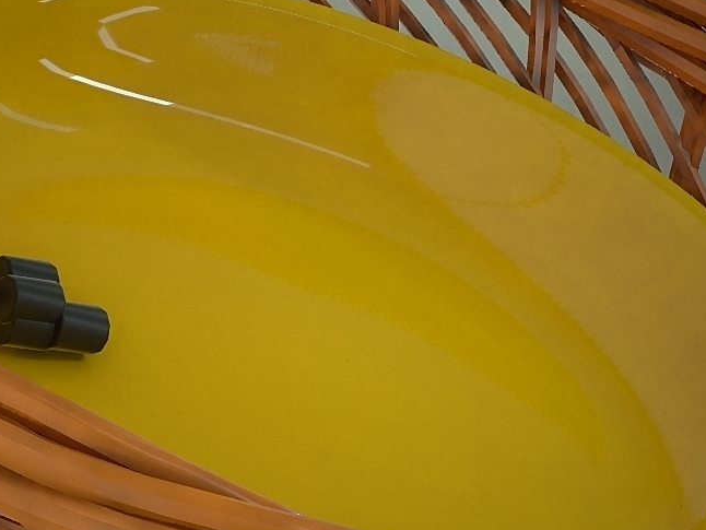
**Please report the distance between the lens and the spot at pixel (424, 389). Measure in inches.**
21.5 in

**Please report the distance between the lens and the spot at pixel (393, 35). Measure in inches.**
23.8 in

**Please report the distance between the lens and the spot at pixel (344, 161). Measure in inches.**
23.6 in

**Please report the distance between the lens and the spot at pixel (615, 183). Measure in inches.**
23.3 in

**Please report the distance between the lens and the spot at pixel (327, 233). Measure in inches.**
23.0 in

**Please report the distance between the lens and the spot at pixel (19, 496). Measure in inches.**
14.5 in

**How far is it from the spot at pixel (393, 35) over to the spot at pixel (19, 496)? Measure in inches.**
9.9 in

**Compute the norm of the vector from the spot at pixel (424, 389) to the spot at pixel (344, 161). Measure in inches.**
2.8 in

